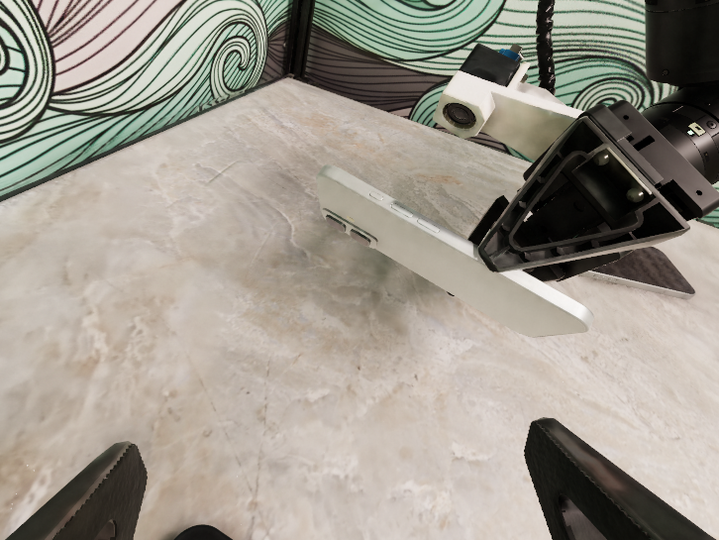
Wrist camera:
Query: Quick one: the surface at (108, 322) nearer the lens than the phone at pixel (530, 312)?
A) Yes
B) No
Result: B
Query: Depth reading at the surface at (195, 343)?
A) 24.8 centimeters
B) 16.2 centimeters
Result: A
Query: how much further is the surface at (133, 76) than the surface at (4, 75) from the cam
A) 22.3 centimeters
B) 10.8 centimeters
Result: B
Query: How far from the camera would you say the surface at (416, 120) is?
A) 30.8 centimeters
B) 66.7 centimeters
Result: B
